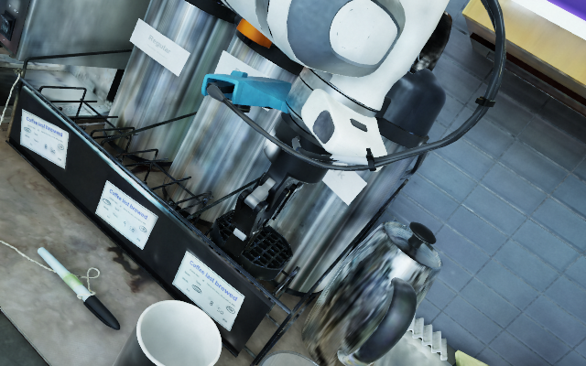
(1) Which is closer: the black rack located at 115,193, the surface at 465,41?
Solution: I'd say the black rack located at 115,193.
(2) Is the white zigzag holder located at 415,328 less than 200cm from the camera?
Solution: Yes
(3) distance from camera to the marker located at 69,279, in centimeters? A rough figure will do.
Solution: The marker located at 69,279 sits about 49cm away.
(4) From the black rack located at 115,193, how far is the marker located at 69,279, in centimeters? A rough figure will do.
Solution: About 12cm, straight-line.
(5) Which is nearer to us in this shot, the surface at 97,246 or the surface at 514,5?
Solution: The surface at 514,5 is nearer the lens.
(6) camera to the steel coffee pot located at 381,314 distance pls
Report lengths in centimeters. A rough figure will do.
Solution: The steel coffee pot located at 381,314 sits about 54cm away.
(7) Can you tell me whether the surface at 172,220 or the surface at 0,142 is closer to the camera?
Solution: the surface at 172,220
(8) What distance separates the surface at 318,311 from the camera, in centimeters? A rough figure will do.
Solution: Depth: 60cm.
